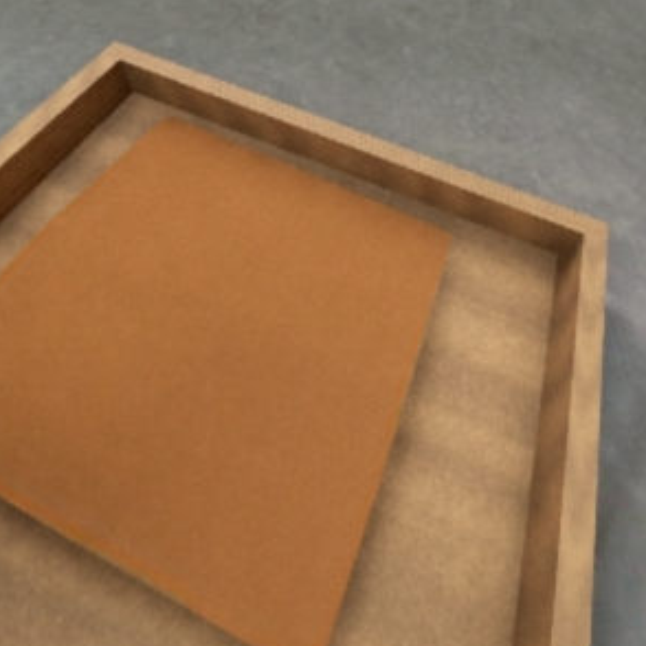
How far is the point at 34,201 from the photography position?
0.146 meters

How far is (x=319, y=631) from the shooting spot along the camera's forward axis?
118mm

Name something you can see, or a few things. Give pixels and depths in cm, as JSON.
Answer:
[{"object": "brown sheet", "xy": [148, 359], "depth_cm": 12.5}]

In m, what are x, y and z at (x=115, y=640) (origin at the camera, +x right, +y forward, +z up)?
(-0.044, 0.121, -0.063)

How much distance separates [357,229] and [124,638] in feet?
0.381

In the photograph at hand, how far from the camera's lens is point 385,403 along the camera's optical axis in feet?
0.415

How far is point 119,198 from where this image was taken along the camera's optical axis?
137mm

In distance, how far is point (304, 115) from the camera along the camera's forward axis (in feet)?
0.464

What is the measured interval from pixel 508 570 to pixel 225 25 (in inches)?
9.57

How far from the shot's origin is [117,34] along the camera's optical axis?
0.179 metres

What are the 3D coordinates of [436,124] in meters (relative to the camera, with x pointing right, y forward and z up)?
(0.054, 0.175, 0.097)

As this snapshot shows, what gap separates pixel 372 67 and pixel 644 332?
16.4 cm

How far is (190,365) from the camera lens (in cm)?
12.5

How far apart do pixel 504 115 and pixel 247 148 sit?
0.414ft

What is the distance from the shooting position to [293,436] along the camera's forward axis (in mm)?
124
